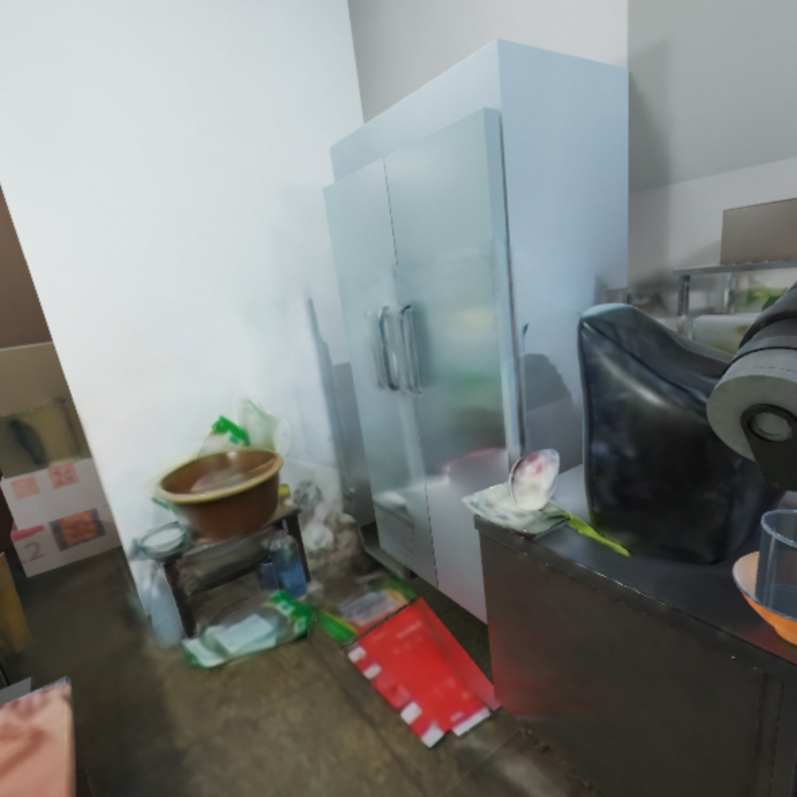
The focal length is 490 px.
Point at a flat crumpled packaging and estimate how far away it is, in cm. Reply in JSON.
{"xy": [349, 630], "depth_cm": 214.2}
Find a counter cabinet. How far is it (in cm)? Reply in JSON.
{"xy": [660, 687], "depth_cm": 96.5}
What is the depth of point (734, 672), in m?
0.829
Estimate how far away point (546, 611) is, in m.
1.182
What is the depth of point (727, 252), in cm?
117.1
